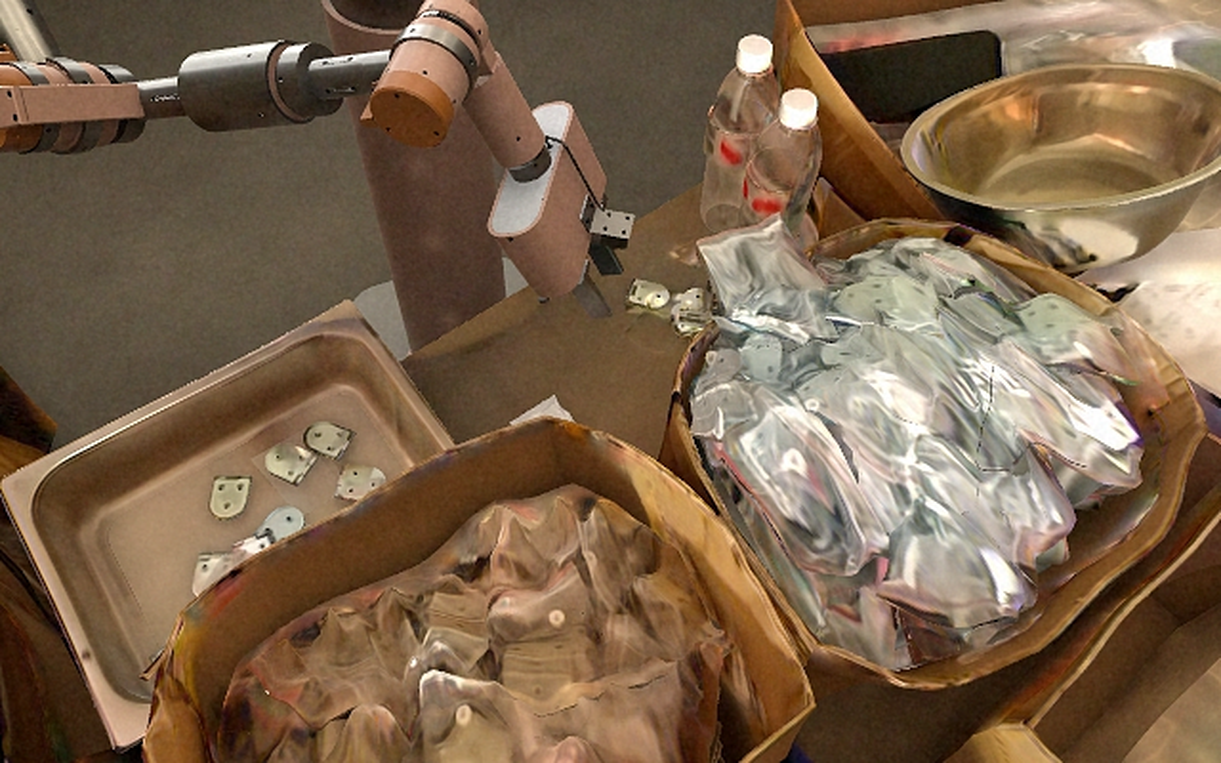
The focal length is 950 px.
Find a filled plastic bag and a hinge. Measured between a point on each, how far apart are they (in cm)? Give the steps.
Filled plastic bag: at (935, 557), depth ≈ 58.2 cm
Hinge: at (643, 300), depth ≈ 97.7 cm
Offset across the image ≈ 25.3 cm
Depth offset = 97.7 − 58.2 = 39.5 cm
Straight-line distance = √(offset across the image² + depth offset²) = √(25.3² + 39.5²) = 46.9 cm
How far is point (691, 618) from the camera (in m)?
0.612
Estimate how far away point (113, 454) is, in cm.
81.1
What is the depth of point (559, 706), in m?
0.578
